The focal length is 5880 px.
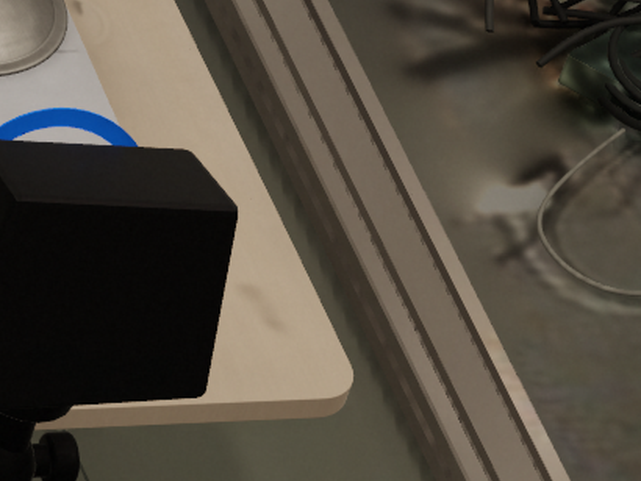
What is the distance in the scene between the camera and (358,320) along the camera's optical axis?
4593 millimetres

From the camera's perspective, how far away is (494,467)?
4.441 meters

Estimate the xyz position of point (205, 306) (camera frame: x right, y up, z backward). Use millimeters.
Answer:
(-51, -29, -2611)

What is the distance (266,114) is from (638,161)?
32.4 cm

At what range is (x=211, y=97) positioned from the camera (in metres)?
3.716

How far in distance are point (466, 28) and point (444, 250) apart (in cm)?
35.1

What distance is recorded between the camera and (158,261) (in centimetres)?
259.2

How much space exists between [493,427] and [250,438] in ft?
0.608

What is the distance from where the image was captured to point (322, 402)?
3.527 meters

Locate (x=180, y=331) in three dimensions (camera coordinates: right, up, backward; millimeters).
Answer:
(-62, -41, -2612)

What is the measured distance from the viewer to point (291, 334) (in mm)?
3561

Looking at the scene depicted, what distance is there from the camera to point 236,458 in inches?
174.58

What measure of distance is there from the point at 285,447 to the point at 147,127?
819 millimetres

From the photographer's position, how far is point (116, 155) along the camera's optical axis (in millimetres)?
2621

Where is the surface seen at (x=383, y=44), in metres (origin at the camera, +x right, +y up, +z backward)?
(0.052, 0.163, -4.872)

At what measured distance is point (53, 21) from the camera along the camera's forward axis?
369.4cm
